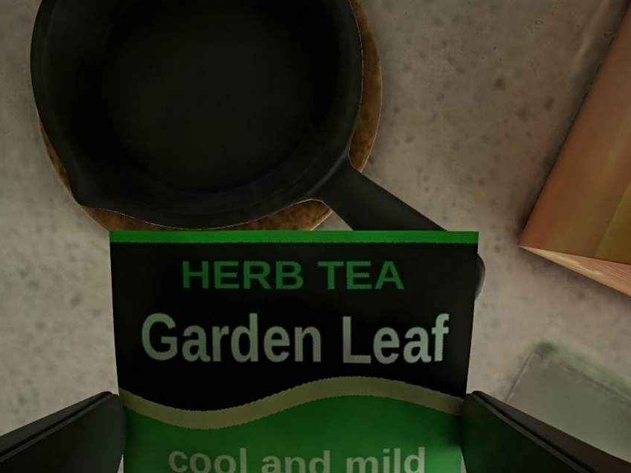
<question>What's the depth of point [572, 115] in this frame in m? Return JSON.</question>
<answer>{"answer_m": 0.209}</answer>
<question>how far point [607, 141] from point [319, 145]
Answer in m. Return JSON.</question>
<answer>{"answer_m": 0.089}</answer>
<question>How far back from the lens is point [319, 145] in m? Return JSON.</question>
<answer>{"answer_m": 0.162}</answer>
<question>Work out how far point [564, 349] is from the camera's viewpoint. Answer in m. Return JSON.</question>
<answer>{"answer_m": 0.212}</answer>
<question>does the camera sit more than 0.3 m from point [607, 141]
Return JSON.</question>
<answer>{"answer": false}</answer>
<question>Of point [430, 191] and point [161, 282], which lies nearer to the camera? Return JSON.</question>
<answer>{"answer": "point [161, 282]"}</answer>
<question>Find the depth of point [557, 409]. Answer in m. Return JSON.</question>
<answer>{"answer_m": 0.213}</answer>
